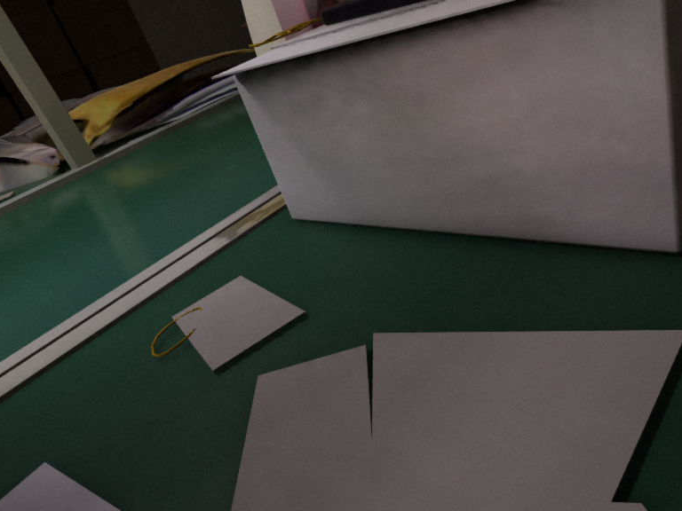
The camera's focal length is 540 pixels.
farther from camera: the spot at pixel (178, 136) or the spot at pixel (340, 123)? the spot at pixel (178, 136)
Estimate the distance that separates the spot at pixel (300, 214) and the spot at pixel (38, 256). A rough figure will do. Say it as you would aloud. eleven inches
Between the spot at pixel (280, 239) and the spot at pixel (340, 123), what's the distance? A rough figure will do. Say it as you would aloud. three inches
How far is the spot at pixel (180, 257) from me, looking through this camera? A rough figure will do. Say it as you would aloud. thirteen inches
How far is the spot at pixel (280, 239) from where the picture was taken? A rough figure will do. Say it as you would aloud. thirteen inches
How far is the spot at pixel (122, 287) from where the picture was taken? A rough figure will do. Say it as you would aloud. thirteen inches
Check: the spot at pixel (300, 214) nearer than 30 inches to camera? yep
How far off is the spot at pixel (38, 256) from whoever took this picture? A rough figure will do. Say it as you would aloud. nineteen inches
